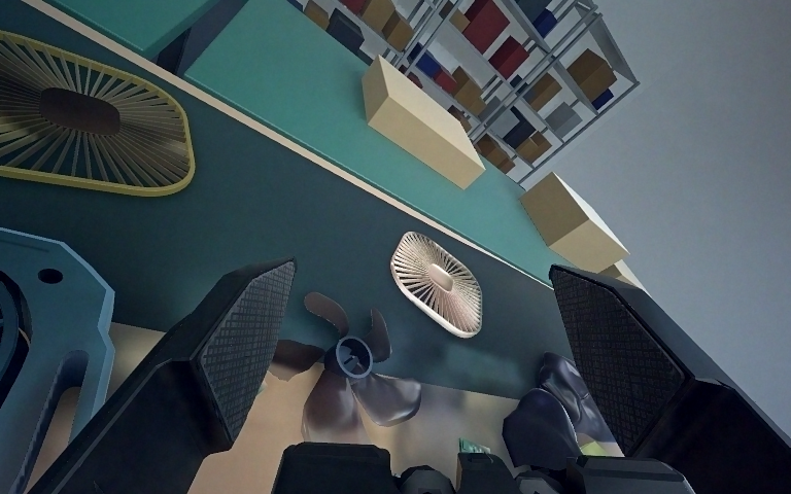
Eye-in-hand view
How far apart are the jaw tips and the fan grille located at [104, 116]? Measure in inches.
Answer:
About 12.4 in.
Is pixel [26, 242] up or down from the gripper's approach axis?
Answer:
For pointing at pixel [26, 242], the required vertical shift in the end effector's frame is down.
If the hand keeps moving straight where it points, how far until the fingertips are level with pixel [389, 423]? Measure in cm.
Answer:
Around 6.8 cm to go.
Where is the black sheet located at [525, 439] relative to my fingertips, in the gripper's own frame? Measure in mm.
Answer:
The hand-frame displacement from the fingertips to the black sheet located at [525, 439] is 129 mm to the right, 307 mm down and 114 mm forward.
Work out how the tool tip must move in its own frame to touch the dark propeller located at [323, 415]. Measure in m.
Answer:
It's 0.064 m to the left, 0.167 m down and 0.048 m forward in the gripper's frame.
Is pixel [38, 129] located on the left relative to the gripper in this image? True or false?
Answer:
True.
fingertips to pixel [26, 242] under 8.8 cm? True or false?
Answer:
False.
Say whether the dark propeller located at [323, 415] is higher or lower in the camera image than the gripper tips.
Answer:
The dark propeller located at [323, 415] is lower in the camera image.
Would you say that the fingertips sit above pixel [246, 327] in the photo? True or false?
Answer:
True.
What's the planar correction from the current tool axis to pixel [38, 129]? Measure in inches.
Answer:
Aligning the claw with pixel [38, 129] in the gripper's frame takes 10.6 in to the left and 0.4 in up.
